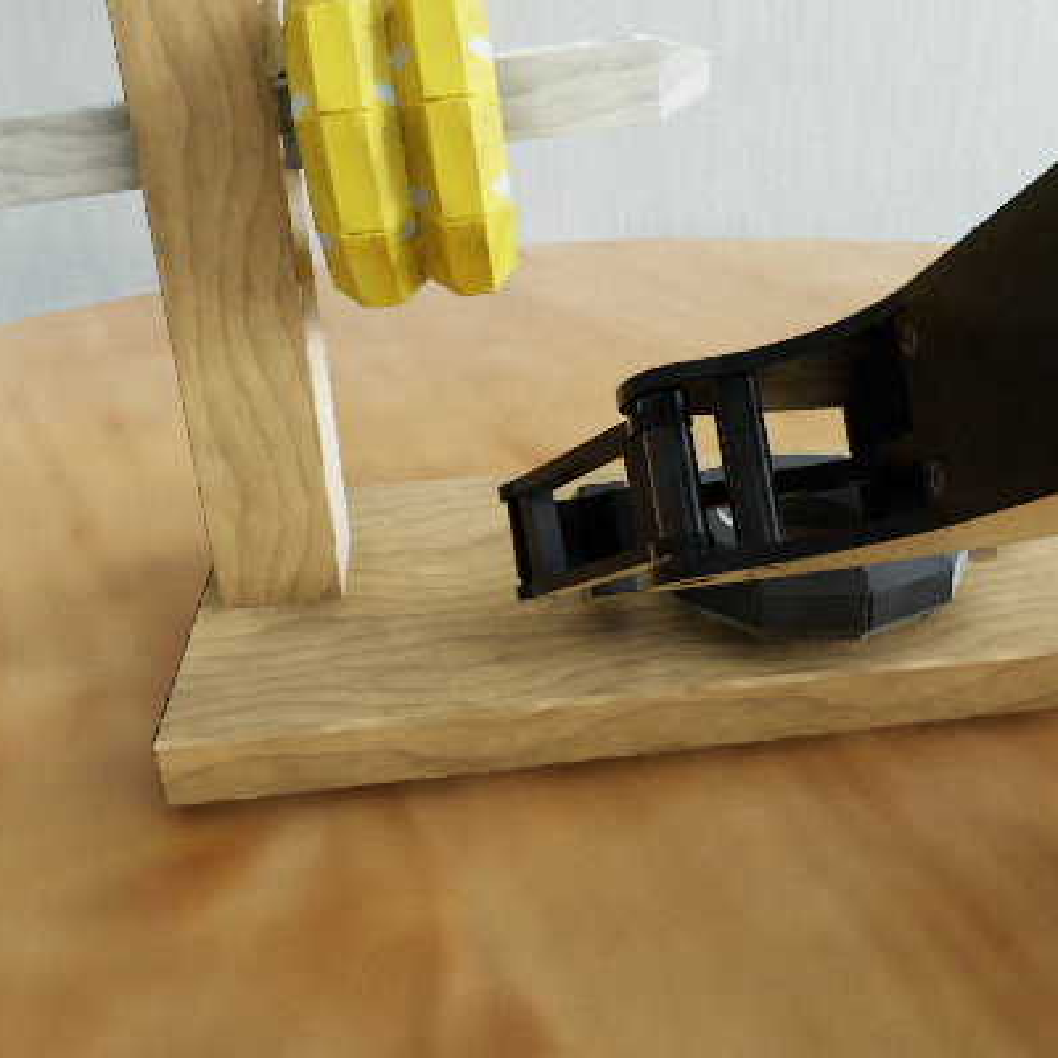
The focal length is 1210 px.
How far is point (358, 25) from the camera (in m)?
0.175
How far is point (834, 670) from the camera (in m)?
0.191
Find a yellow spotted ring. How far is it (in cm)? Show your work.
Location: (443, 133)
Edge pixels: (405, 151), (502, 137)
Size in pixels = sqrt((502 - 405)^2 + (151 - 137)^2) = 98 px
True size ≈ 1.4 cm
Distance from the camera = focal length * true size / size in pixels = 1210 * 1.4 / 98 = 17.3 cm
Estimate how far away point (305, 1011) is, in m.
0.149
